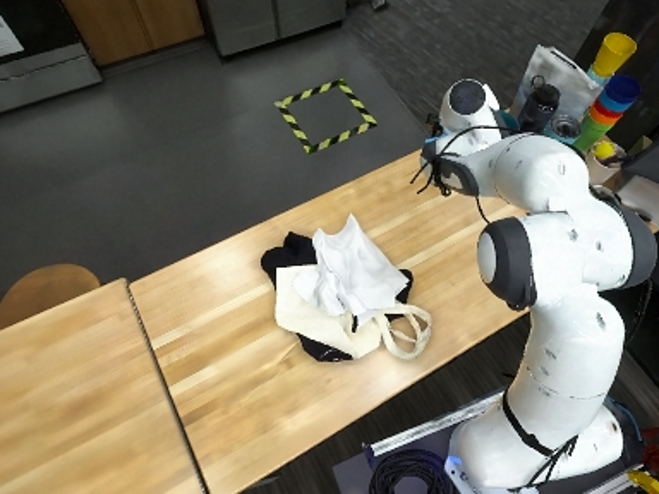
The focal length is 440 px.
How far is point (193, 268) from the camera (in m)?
1.196
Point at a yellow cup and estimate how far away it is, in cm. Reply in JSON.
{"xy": [603, 67], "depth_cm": 124.7}
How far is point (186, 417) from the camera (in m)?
1.028
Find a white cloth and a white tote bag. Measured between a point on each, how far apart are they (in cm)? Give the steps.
White cloth: at (347, 258), depth ≈ 115.7 cm
White tote bag: at (290, 318), depth ≈ 111.3 cm
Difference across the image ≈ 20.9 cm
Depth difference = 115.7 - 111.3 = 4.4 cm
Total distance = √(difference across the image² + depth difference²) = √(20.9² + 4.4²) = 21.4 cm
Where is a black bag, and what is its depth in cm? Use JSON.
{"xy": [287, 256], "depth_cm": 118.1}
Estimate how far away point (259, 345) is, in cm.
111.0
